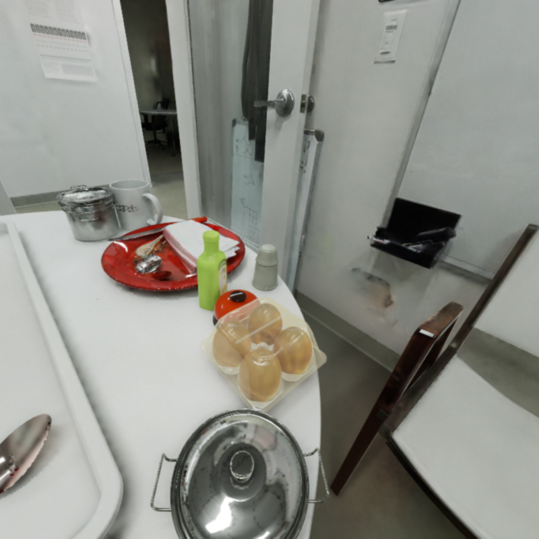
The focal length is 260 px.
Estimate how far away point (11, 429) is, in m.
0.242
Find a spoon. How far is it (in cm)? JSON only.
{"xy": [11, 451], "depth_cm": 22.2}
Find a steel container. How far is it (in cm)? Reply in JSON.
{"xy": [85, 232], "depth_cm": 53.8}
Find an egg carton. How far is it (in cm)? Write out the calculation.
Position in the image: (256, 356)
Edge pixels: (232, 310), (295, 387)
Size in the image = √((295 − 232)² + (387 − 310)²) = 99 px
Real size ≈ 10.1 cm
Distance from the camera = focal length × real size / size in the image = 260 × 10.1 / 99 = 26.5 cm
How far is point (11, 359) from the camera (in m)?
0.303
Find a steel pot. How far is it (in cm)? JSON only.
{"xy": [174, 471], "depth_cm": 19.3}
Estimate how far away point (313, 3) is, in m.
0.817
